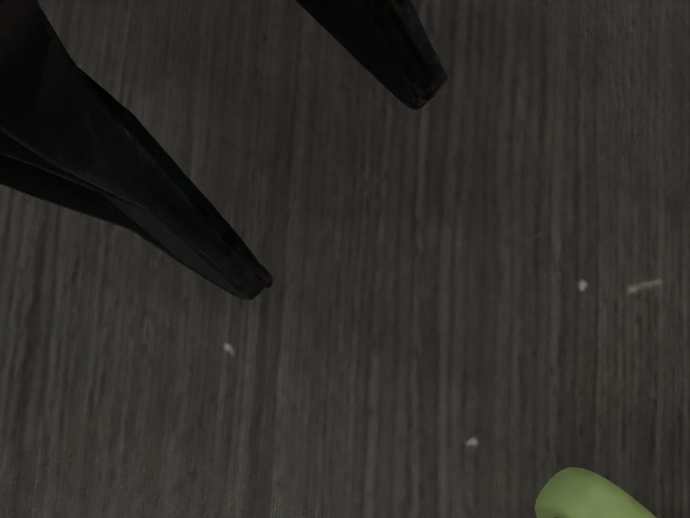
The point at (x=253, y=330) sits 18.8 inches from the camera.
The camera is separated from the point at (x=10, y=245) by 19.1 inches.
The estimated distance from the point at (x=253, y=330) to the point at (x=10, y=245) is 3.0 inches.
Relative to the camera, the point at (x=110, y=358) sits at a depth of 18.6 inches.
